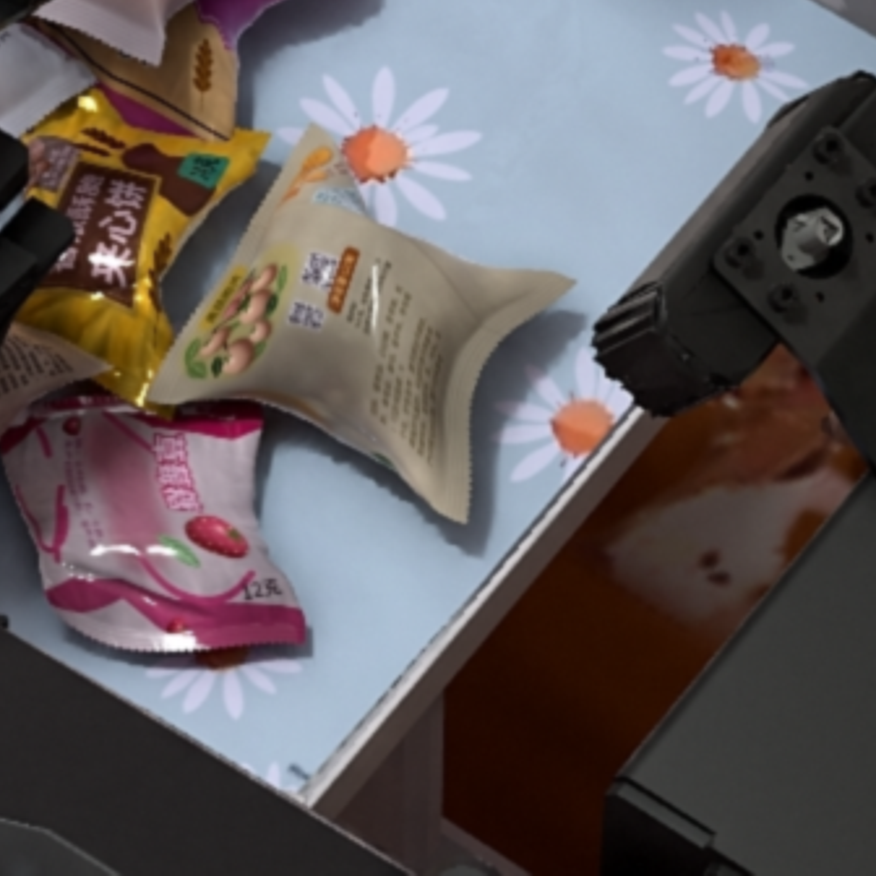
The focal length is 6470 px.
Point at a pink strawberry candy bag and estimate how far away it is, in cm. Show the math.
Pixel: (152, 491)
Opposite edges: (36, 549), (252, 506)
Apparent size = √((252 − 36)² + (549 − 506)²) = 220 px
Actual size ≈ 7.5 cm
Depth = focal length × actual size / apparent size = 6470 × 7.5 / 220 = 220.6 cm
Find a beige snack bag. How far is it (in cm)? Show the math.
Pixel: (376, 361)
Opposite edges: (229, 261), (479, 375)
Apparent size = √((479 − 229)² + (375 − 261)²) = 275 px
Actual size ≈ 9.7 cm
Depth = focal length × actual size / apparent size = 6470 × 9.7 / 275 = 228.2 cm
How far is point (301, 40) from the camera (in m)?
2.278
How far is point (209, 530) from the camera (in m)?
2.139
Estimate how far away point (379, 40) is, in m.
2.276
